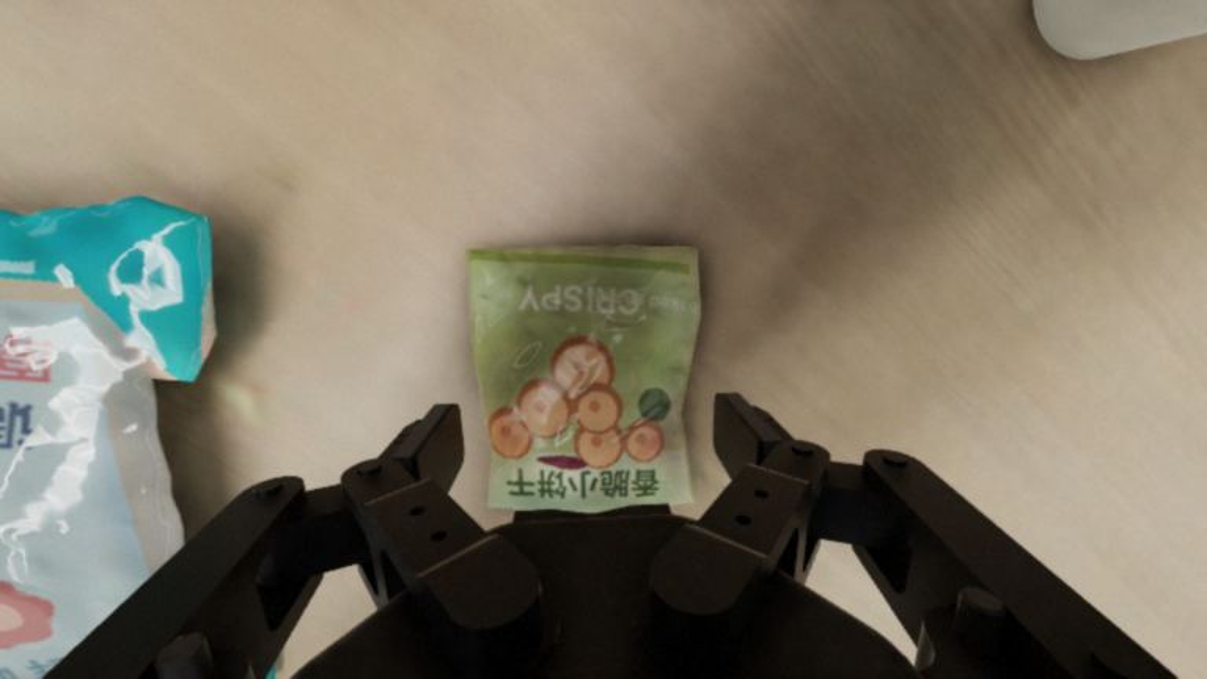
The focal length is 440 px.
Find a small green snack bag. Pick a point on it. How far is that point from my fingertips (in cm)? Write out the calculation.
Where the fingertips would meet: at (589, 417), depth ≈ 15.3 cm
Small green snack bag: at (599, 352), depth ≈ 16.1 cm
Forward = object depth - fingertip depth = 16.1 - 15.3 = 0.8 cm
Right of the fingertips ≈ 0.4 cm
Down from the fingertips ≈ -2.2 cm
Total distance = √(forward² + right² + down²) = √(0.8² + 0.4² + (-2.2)²) = 2.4 cm
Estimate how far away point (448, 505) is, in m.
0.078
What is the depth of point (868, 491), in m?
0.096
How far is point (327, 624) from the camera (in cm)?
22.0
